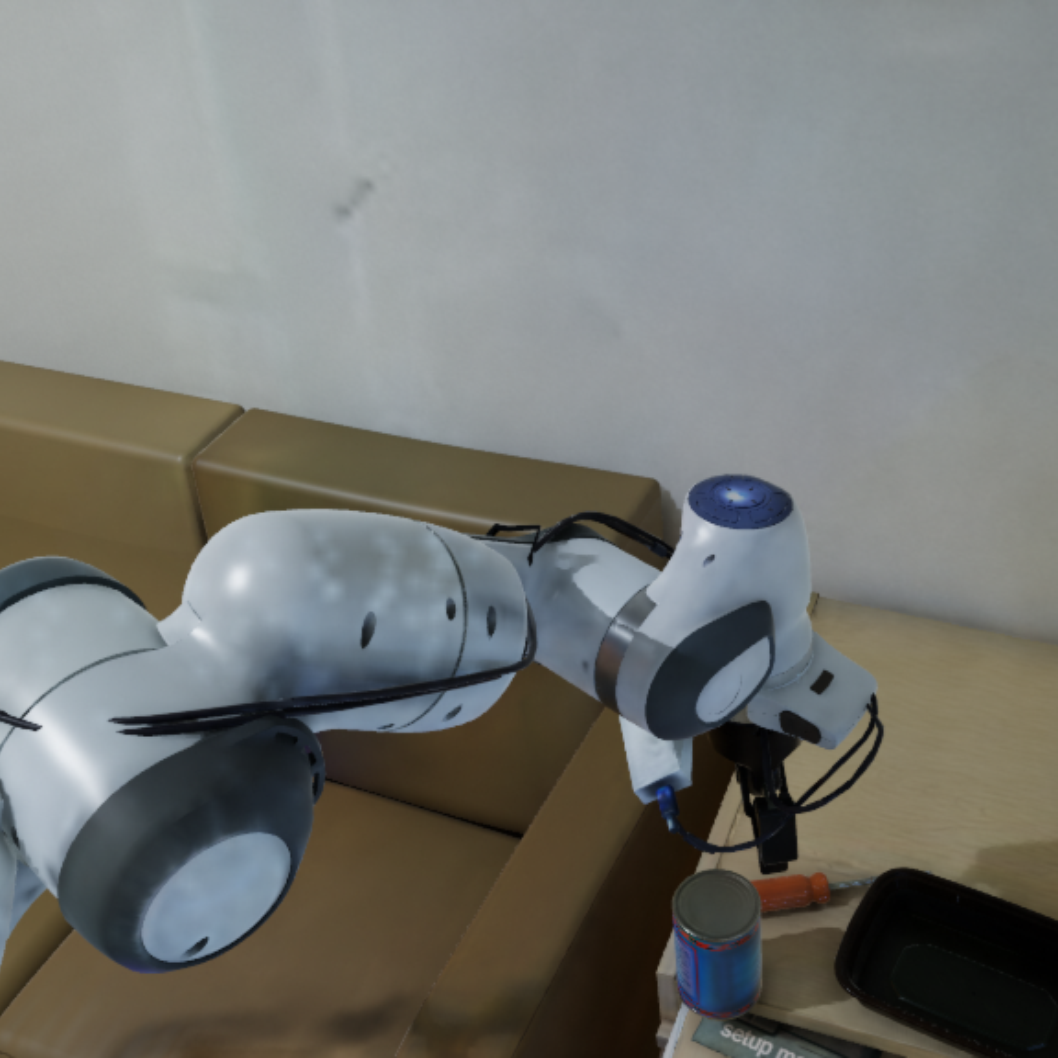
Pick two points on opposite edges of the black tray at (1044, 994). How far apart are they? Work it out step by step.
Real span ≈ 14.1 cm
Endpoints: (951, 1046), (1009, 902)
Span in the image = √((1009 - 951)² + (1046 - 902)²) = 155 px
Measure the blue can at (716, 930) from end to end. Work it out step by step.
Real span ≈ 13.5 cm
Endpoints: (715, 869), (719, 1020)
Span in the image = √((719 - 715)² + (1020 - 869)²) = 151 px
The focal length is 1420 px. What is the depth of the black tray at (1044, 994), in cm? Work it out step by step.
Distance from the camera = focal length · real span / span in the image = 1420 · 14.1 / 155 = 129.2 cm
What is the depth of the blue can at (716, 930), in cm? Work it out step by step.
Distance from the camera = focal length · real span / span in the image = 1420 · 13.5 / 151 = 127.0 cm
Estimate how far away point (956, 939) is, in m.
1.28
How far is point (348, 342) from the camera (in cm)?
172.9
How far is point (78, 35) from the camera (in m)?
1.62
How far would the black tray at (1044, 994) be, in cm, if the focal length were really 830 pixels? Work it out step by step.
Distance from the camera = focal length · real span / span in the image = 830 · 14.1 / 155 = 75.5 cm
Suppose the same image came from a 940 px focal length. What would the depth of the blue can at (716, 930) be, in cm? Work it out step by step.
Distance from the camera = focal length · real span / span in the image = 940 · 13.5 / 151 = 84.0 cm
